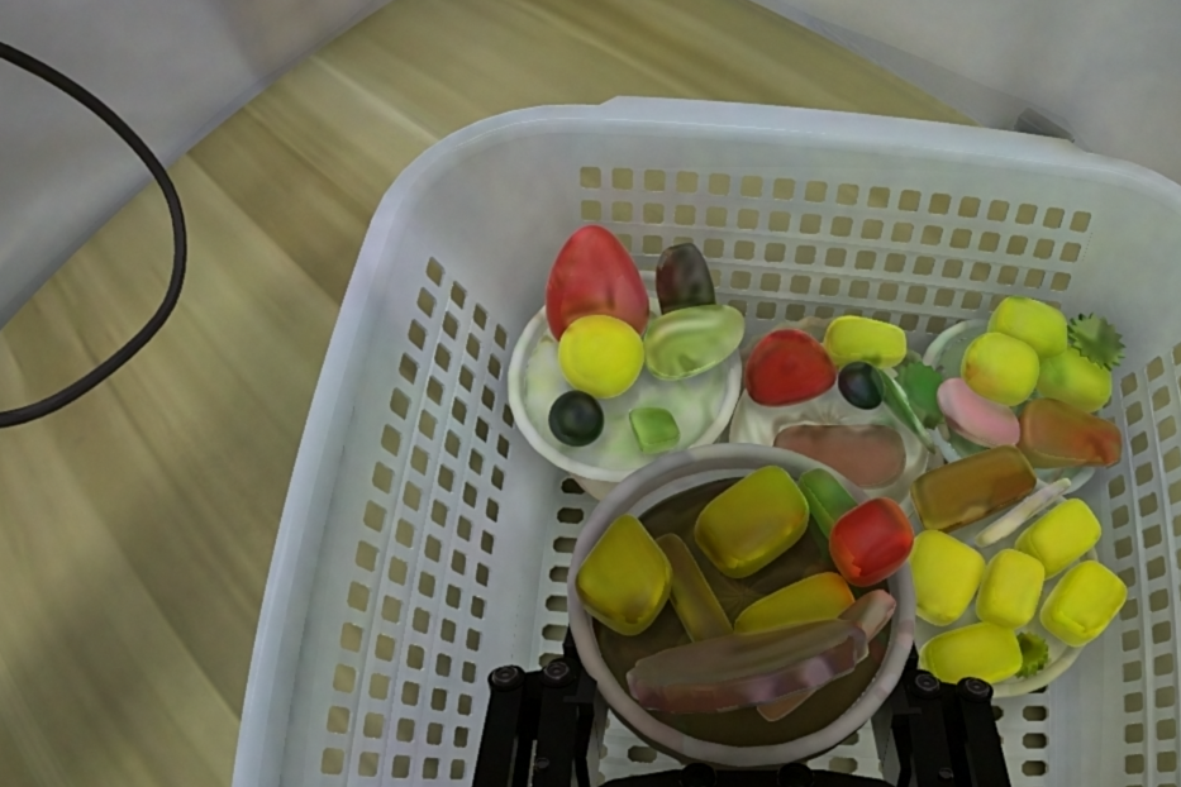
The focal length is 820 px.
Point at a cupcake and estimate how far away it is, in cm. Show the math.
Pixel: (643, 367)
Endpoints: (576, 481), (686, 243)
Size in the image = sqrt((686 - 576)^2 + (481 - 243)^2) = 262 px
Real size: about 7.2 cm
Distance from the camera = focal length * real size / size in the image = 820 * 7.2 / 262 = 22.5 cm
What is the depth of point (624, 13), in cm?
39.5
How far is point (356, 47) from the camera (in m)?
0.384
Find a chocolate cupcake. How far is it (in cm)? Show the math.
Pixel: (815, 591)
Endpoints: (567, 606), (916, 606)
Size in the image = 916 - 567 = 349 px
Real size: about 6.8 cm
Distance from the camera = focal length * real size / size in the image = 820 * 6.8 / 349 = 16.0 cm
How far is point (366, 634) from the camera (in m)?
0.177
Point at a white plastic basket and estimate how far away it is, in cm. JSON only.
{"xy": [1153, 286], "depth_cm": 23.7}
